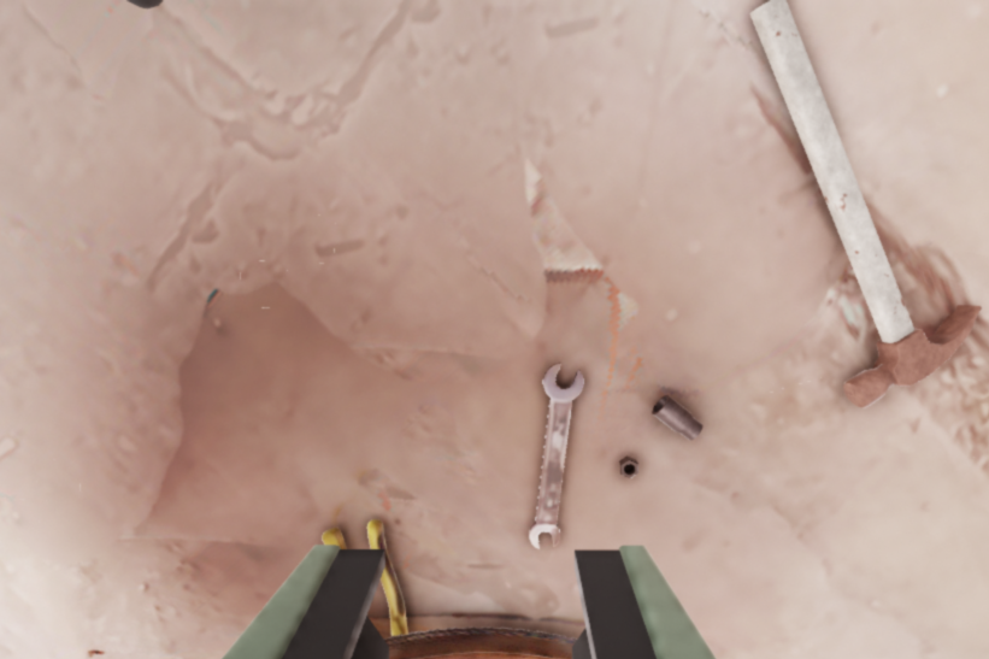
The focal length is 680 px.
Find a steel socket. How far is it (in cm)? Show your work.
Pixel: (676, 418)
Edges: (657, 402), (698, 434)
Size in the image = sqrt((698 - 657)^2 + (434 - 402)^2) = 52 px
True size: about 4.1 cm
Distance = focal length * true size / size in the image = 680 * 4.1 / 52 = 53.6 cm
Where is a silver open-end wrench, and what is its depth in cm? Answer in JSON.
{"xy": [551, 474], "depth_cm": 56.7}
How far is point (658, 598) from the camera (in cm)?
9.7
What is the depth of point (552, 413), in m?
0.56
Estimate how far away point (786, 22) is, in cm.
48.0
